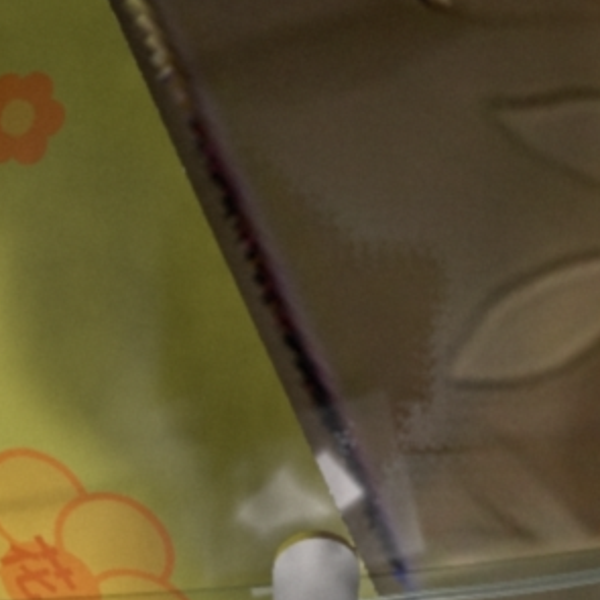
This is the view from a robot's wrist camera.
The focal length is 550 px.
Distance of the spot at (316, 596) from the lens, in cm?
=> 6.1cm
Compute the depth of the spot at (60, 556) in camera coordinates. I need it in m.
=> 0.088m
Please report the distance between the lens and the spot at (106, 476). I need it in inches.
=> 3.4in
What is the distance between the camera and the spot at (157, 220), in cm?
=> 7.9cm
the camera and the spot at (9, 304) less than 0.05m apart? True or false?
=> false
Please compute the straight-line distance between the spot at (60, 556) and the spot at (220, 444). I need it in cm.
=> 4.0cm
